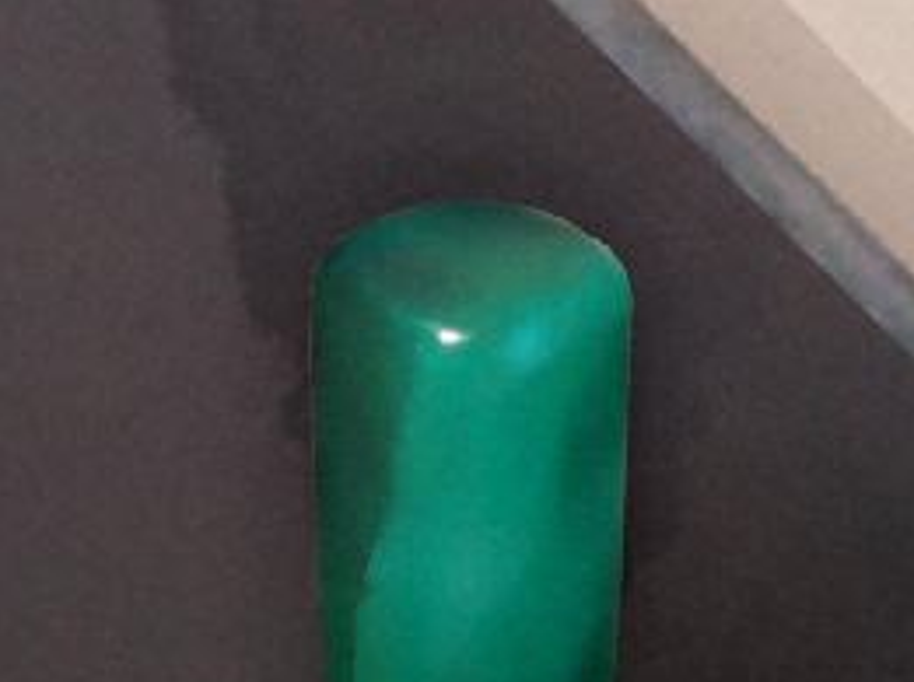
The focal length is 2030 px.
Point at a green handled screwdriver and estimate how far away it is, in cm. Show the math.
Pixel: (478, 634)
Edge pixels: (322, 655), (615, 655)
Apparent size = 615 − 322 = 293 px
Physical size ≈ 2.1 cm
Depth = focal length × physical size / apparent size = 2030 × 2.1 / 293 = 14.5 cm
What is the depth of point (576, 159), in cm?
15.7
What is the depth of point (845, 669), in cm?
17.6
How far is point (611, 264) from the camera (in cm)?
13.8
